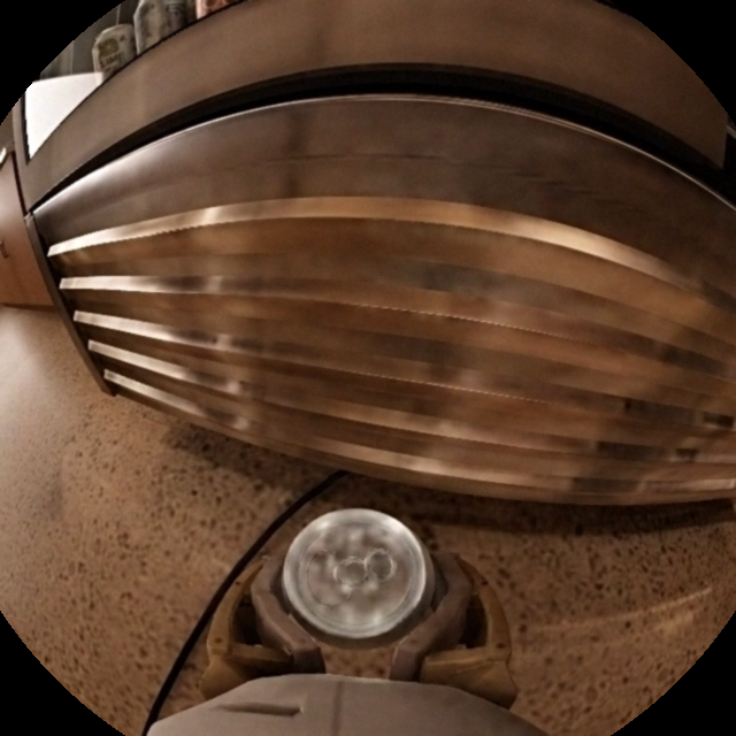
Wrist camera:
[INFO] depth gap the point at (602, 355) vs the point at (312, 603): 5.7 centimeters
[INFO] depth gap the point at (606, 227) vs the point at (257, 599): 2.1 centimeters
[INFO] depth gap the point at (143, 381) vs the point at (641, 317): 19.3 centimeters
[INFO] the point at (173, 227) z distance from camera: 16.0 centimeters
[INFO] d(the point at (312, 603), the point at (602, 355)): 19.5 centimeters
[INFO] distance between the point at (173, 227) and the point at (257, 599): 21.6 centimeters
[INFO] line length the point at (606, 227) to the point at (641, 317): 6.2 centimeters
